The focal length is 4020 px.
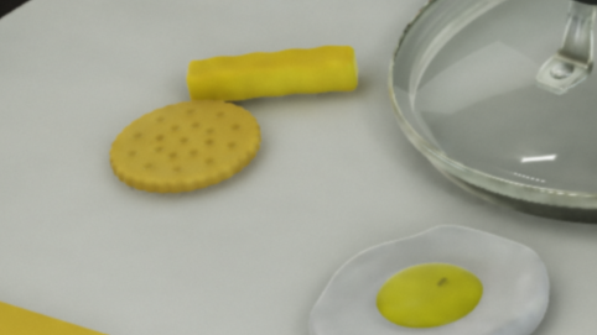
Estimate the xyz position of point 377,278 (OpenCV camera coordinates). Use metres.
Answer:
(0.023, 0.032, 1.154)

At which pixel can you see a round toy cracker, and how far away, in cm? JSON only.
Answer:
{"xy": [177, 152], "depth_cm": 123.5}

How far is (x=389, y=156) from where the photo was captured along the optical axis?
1224 millimetres

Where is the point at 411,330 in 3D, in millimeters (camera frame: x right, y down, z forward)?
(32, 46, 1129)

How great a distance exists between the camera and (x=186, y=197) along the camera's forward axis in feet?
4.01

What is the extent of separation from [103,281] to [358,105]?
112 mm

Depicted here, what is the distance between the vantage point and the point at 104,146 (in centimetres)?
125.5

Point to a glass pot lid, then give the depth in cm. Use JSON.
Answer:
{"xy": [555, 72], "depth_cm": 119.5}

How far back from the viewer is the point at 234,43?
129.6cm

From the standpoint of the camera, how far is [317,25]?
1.30 meters

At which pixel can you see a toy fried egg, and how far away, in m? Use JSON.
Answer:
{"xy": [497, 289], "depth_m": 1.139}

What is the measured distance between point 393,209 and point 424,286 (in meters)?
0.07

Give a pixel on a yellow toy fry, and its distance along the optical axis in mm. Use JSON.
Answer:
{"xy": [323, 72], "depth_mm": 1255}

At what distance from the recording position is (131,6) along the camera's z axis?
132.7cm

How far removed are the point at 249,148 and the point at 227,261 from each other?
0.05 metres

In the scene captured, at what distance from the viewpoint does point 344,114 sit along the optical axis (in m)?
1.25

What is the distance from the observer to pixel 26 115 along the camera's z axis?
1278mm
